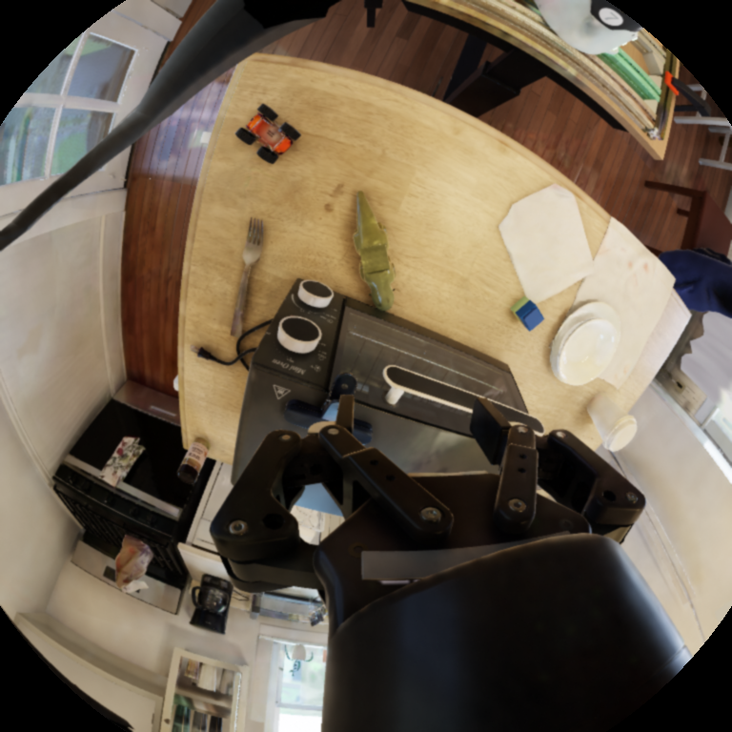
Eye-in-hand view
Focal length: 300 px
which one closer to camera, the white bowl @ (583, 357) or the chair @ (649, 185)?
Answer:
The white bowl is the nearer one.
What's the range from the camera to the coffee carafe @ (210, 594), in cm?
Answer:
I'd estimate 111.1 centimeters.
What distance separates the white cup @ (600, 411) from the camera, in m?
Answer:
Looks like 0.498 meters.
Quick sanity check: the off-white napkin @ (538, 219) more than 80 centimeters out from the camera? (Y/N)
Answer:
N.
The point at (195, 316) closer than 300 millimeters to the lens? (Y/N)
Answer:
N.
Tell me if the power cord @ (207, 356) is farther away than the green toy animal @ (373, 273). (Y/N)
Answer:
Y.
